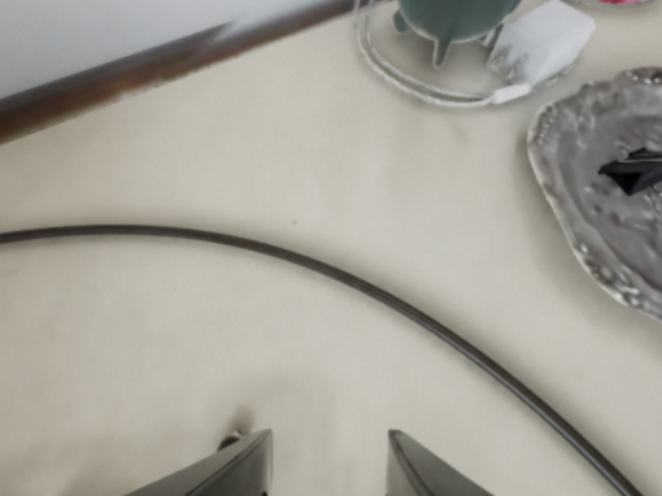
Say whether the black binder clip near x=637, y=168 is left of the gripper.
no

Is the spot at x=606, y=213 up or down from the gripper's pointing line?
up

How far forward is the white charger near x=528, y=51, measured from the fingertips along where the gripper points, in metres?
around 0.106 metres

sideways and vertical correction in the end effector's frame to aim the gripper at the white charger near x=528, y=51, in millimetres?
right 121 millimetres, up 179 millimetres

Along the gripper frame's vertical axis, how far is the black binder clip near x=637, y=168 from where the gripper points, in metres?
up 0.093 metres

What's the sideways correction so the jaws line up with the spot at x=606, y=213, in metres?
right 0.142 metres

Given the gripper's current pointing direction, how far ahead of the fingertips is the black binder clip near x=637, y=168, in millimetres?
around 75 millimetres

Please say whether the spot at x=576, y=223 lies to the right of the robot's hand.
yes

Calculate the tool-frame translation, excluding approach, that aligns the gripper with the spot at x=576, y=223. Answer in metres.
right 0.112 metres, up 0.063 metres

